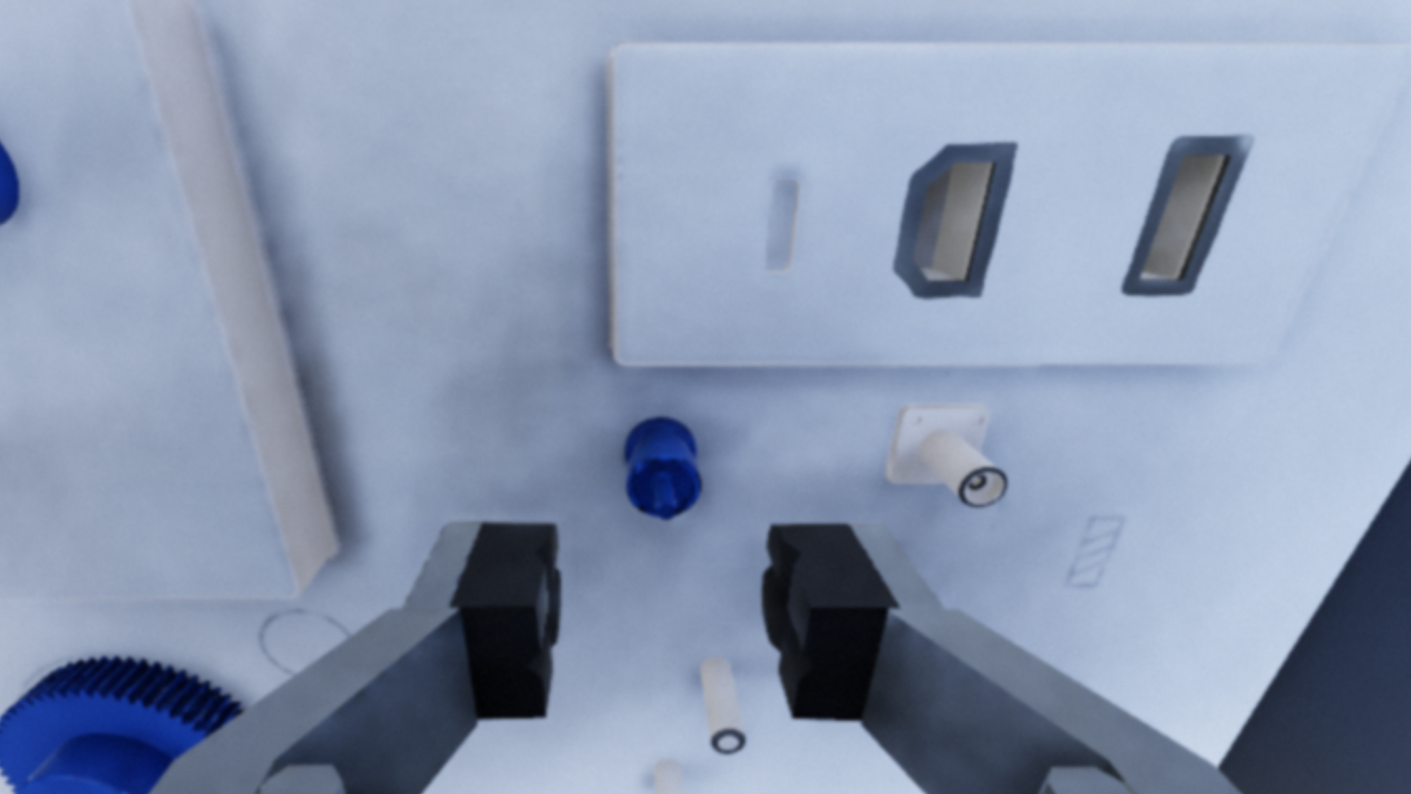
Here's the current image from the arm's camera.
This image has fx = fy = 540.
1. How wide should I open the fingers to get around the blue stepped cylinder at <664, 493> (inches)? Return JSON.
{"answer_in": 0.5}
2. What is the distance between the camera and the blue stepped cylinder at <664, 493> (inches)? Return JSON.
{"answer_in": 3.7}
